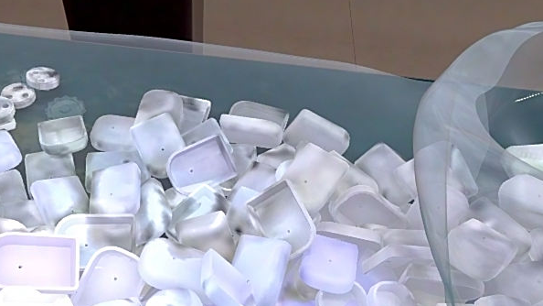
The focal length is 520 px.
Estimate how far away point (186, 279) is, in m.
0.195
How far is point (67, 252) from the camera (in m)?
0.198
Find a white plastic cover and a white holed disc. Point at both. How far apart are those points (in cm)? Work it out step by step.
White plastic cover: at (265, 135), depth ≈ 25.8 cm
White holed disc: at (44, 78), depth ≈ 28.6 cm
Difference across the image ≈ 12.7 cm
Depth difference = 28.6 − 25.8 = 2.8 cm
Straight-line distance = √(difference across the image² + depth difference²) = √(12.7² + 2.8²) = 13.0 cm
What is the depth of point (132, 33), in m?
0.647
